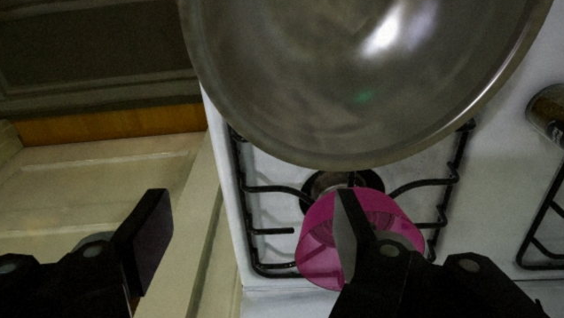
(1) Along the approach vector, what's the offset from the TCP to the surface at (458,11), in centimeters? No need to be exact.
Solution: 10 cm.
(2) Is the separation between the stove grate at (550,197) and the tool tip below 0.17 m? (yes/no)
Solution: No.
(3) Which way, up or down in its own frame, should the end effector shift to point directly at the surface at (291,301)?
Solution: Down.
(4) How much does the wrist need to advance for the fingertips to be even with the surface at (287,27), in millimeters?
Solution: 133 mm.
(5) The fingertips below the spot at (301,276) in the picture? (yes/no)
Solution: No.
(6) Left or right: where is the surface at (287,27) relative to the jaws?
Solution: Right.
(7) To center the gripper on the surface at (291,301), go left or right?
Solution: Right.
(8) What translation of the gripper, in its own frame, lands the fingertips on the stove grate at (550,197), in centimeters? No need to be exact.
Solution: Right by 31 cm / down by 10 cm / forward by 20 cm.
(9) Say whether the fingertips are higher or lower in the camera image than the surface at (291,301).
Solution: Higher.
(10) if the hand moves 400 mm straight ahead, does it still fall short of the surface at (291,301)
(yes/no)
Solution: No.
